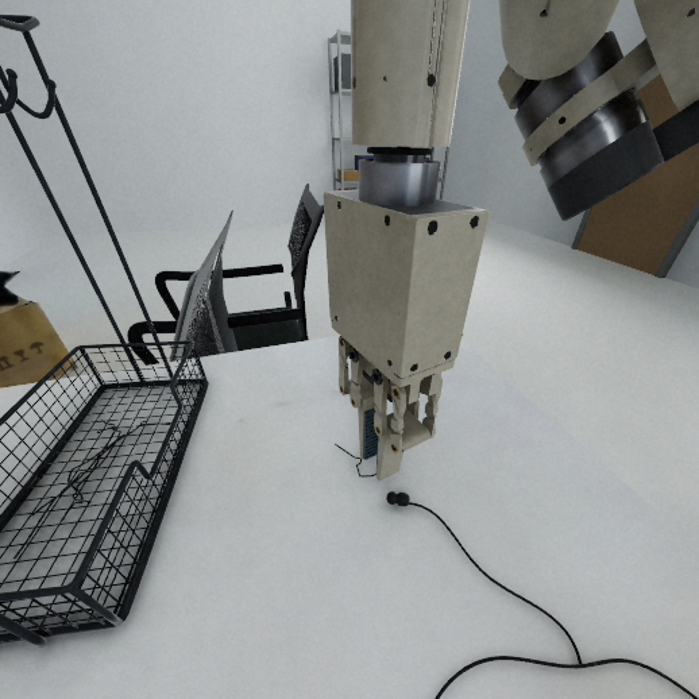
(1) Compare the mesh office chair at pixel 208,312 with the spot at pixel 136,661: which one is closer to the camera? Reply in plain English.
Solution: Out of the mesh office chair at pixel 208,312 and the spot at pixel 136,661, closest to the camera is the spot at pixel 136,661.
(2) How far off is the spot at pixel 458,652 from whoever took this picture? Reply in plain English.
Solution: Measured from the camera, the spot at pixel 458,652 is 16.0 cm away.
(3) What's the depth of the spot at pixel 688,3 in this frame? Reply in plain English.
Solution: By my estimate, the spot at pixel 688,3 is 21.4 cm from the camera.
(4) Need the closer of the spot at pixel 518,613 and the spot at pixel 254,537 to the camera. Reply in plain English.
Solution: Comparing how far the spot at pixel 518,613 and the spot at pixel 254,537 are from the camera, the nearer is the spot at pixel 518,613.
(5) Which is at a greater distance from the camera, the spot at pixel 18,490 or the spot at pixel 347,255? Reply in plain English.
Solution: Depth comparison of the spot at pixel 18,490 and the spot at pixel 347,255: the farther is the spot at pixel 18,490.
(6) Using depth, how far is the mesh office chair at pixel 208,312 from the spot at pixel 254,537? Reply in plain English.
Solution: The straight-line distance between the mesh office chair at pixel 208,312 and the spot at pixel 254,537 is 67.9 cm.
